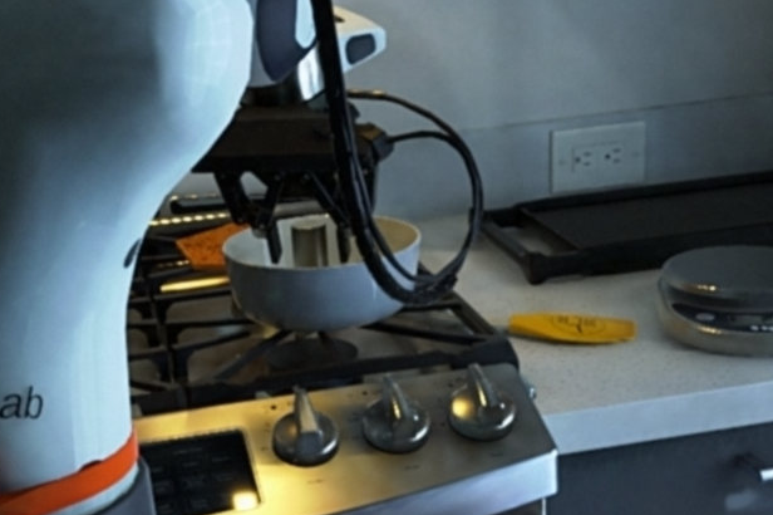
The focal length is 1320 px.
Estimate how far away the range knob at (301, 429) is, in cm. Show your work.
Physical size ≈ 5.2 cm
Edges: (279, 417), (338, 450)
Size in pixels = sqrt((338 - 279)^2 + (450 - 417)^2) = 68 px
Depth = focal length * physical size / size in pixels = 1320 * 5.2 / 68 = 100.9 cm
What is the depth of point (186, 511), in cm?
97.4
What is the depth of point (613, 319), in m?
1.243
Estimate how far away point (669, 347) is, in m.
1.178
